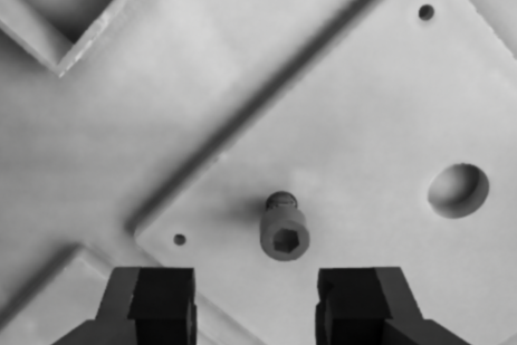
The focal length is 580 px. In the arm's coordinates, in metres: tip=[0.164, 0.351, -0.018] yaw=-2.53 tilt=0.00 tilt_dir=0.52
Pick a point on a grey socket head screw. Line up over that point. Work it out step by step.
Grey socket head screw: at (277, 221)
Spot straight below the gripper: (252, 172)
Offset right in the picture ≈ 0.007 m
Offset up in the picture ≈ -0.005 m
Picture right, in the arm's axes = (cos(yaw), sin(yaw)) = (cos(-2.53), sin(-2.53)) = (-0.819, -0.574)
Picture up, in the arm's axes = (-sin(yaw), cos(yaw)) = (0.574, -0.819)
Move = offset right × picture right + offset up × picture up = 0.007 × (-0.819, -0.574) + (-0.005) × (0.574, -0.819) = (-0.009, 0.000) m
Goal = tip + move = (0.164, 0.351) + (-0.009, 0.000) = (0.155, 0.351) m
Distance to move = √((-0.009)² + 0.000²) = 0.009 m
Lined up already (within 0.02 m)? 0.009 < 0.02, so yes
